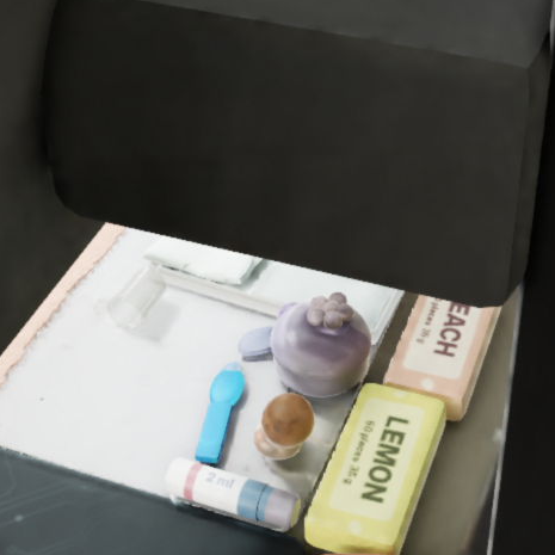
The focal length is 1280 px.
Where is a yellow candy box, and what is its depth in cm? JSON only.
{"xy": [362, 481], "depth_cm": 52.4}
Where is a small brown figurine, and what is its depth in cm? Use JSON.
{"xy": [277, 432], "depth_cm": 53.1}
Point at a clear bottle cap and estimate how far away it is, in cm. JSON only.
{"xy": [137, 293], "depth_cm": 61.0}
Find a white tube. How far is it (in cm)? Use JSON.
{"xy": [180, 480], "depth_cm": 52.9}
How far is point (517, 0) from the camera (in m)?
0.262
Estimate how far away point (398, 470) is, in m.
0.528
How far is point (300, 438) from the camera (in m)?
0.533
